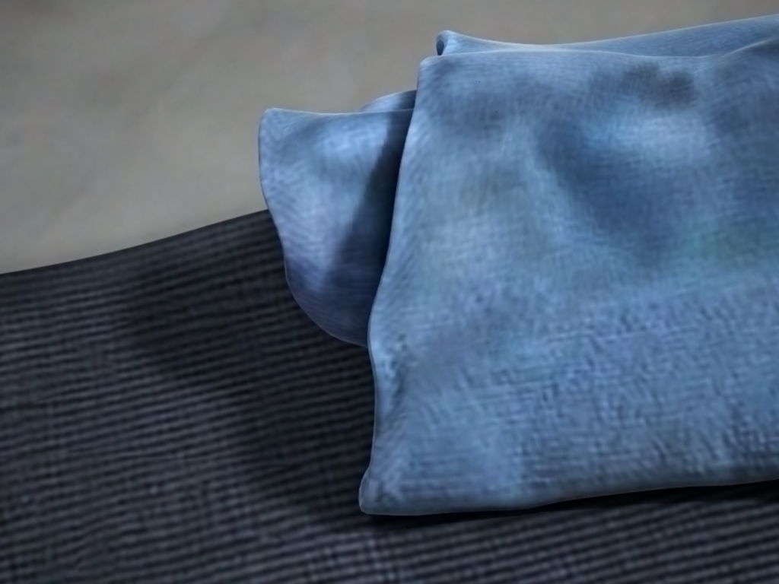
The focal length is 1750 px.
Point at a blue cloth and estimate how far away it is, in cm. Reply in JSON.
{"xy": [625, 215], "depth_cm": 33.4}
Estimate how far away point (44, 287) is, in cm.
40.3
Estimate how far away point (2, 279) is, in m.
0.406
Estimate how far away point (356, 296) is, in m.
0.344
